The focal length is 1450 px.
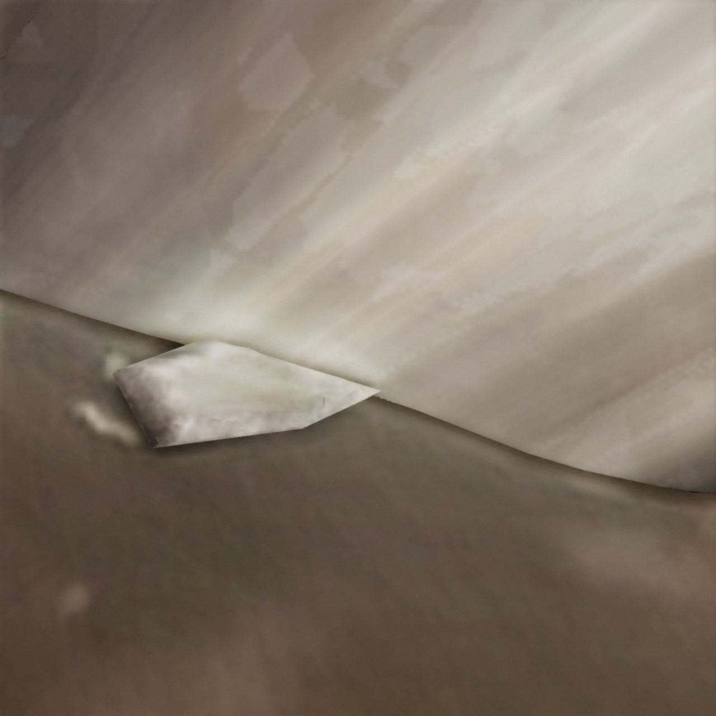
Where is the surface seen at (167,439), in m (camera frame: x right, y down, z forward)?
(-0.038, 0.016, 0.289)

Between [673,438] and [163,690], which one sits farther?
[673,438]

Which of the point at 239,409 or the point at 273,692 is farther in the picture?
the point at 239,409

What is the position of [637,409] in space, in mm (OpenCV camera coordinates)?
(53, 10, 273)

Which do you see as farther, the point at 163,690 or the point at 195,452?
the point at 195,452

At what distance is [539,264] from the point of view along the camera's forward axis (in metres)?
0.254

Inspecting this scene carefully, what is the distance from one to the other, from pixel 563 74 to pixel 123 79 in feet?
0.267

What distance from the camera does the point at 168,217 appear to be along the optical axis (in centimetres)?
28.0

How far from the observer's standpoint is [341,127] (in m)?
0.240

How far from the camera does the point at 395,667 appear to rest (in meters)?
0.262

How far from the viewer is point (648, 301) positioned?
24.9 cm

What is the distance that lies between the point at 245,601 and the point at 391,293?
0.211ft

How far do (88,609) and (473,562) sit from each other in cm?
7.4

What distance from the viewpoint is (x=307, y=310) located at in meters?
0.292

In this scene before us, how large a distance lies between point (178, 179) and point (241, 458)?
0.203 ft

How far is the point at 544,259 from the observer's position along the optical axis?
25.2 centimetres

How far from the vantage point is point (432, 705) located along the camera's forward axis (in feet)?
0.841

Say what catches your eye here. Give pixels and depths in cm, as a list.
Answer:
- scrap [224,405]: 29.1 cm
